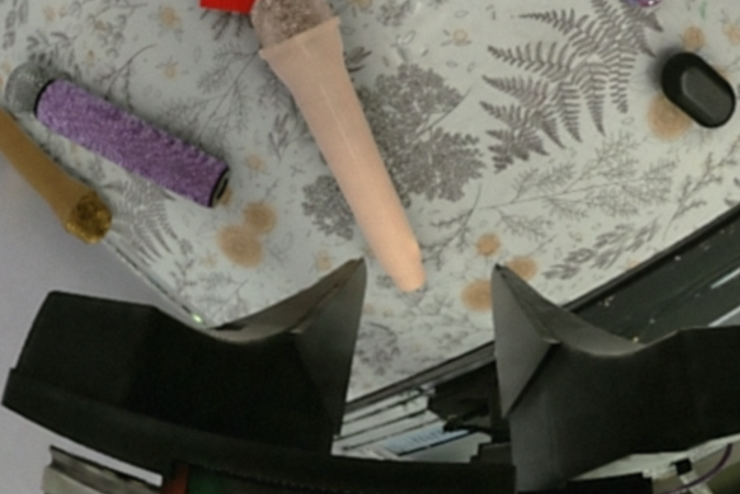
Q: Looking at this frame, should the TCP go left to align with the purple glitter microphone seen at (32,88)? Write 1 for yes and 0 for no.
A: 1
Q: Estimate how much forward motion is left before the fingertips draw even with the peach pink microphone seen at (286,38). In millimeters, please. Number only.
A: 117
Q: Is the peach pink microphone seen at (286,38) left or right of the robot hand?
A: left
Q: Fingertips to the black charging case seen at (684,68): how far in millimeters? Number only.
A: 210
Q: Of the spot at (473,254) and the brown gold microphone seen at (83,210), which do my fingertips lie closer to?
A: spot at (473,254)
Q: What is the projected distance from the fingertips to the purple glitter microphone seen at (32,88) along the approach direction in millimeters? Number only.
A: 130
